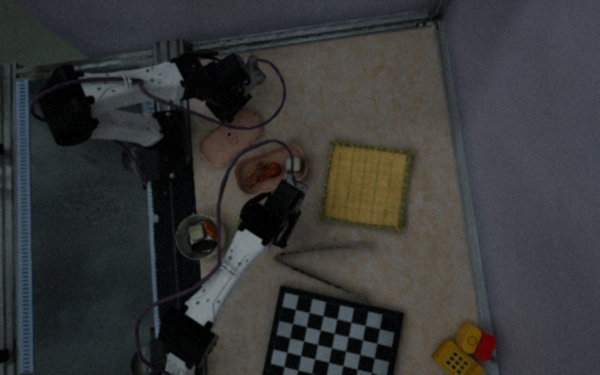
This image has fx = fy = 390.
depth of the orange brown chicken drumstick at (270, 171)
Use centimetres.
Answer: 104.6 cm
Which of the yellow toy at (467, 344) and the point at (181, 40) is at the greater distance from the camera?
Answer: the point at (181, 40)
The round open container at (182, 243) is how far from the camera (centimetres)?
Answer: 102.4 cm
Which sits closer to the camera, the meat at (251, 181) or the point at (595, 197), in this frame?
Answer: the point at (595, 197)
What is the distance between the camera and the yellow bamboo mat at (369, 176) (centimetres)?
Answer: 104.0 cm
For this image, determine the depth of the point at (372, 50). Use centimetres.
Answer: 108.5 cm
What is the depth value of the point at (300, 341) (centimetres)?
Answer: 99.3 cm
